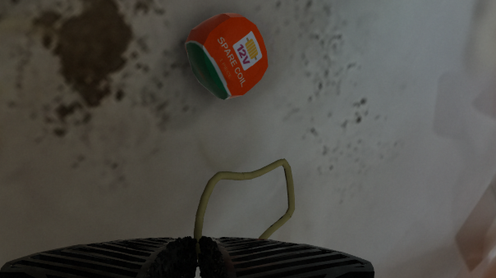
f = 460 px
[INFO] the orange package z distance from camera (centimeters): 19.6
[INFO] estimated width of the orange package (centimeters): 3.5
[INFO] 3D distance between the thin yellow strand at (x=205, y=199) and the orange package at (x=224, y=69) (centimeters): 9.2
